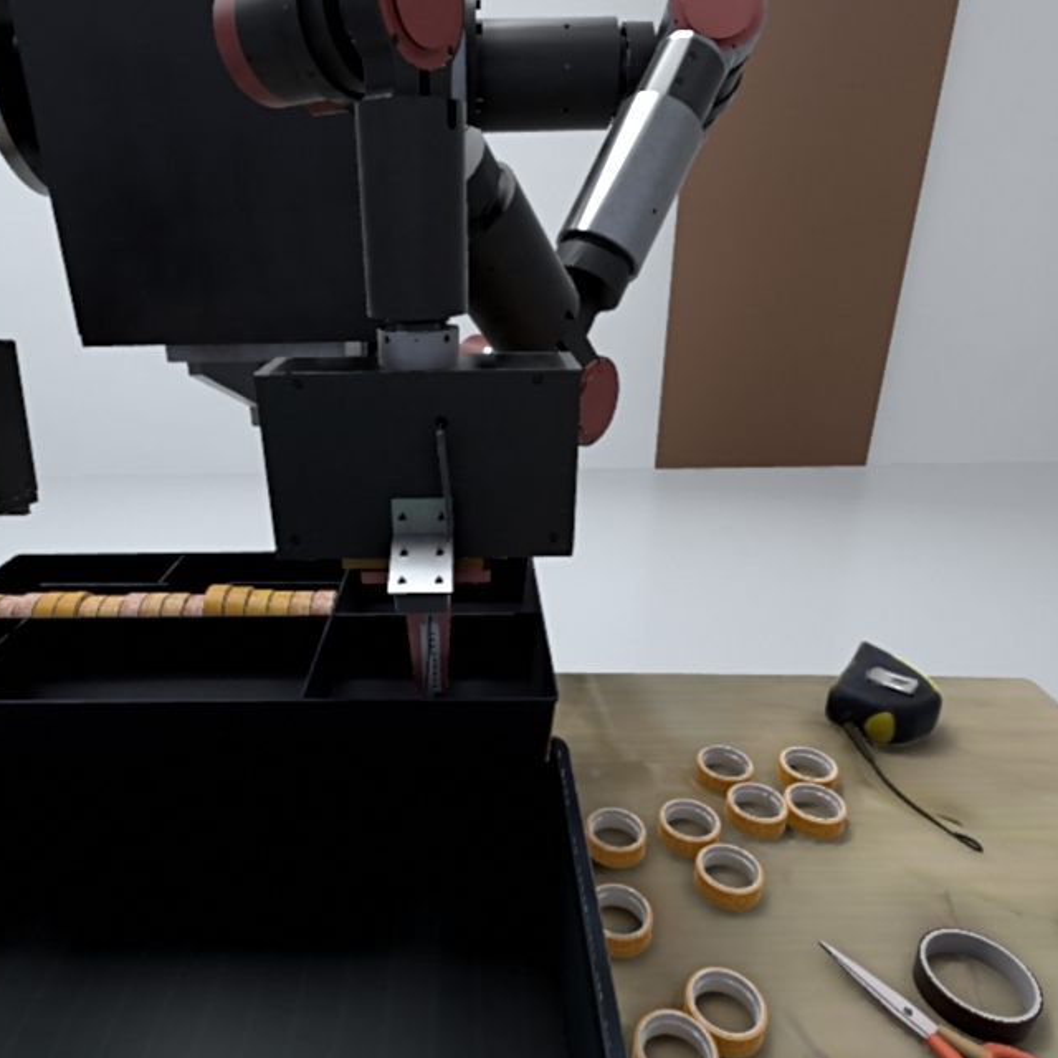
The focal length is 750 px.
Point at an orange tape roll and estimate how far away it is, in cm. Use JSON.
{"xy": [690, 809], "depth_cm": 45.3}
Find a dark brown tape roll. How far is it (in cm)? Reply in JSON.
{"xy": [986, 953], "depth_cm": 36.3}
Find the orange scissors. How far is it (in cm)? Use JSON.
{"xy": [948, 1052], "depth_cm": 31.9}
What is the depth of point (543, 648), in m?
0.396
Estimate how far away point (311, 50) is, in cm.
28.9
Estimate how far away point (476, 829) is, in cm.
42.0
